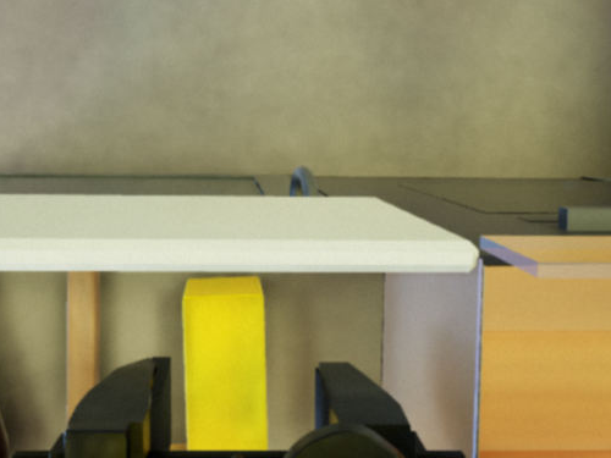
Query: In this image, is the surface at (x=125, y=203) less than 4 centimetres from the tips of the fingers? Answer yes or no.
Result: no
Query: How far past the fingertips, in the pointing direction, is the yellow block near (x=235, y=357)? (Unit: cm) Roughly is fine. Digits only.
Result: 4
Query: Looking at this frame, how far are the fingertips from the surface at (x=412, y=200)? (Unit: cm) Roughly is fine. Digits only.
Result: 29
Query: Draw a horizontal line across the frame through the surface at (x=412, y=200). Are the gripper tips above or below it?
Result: below
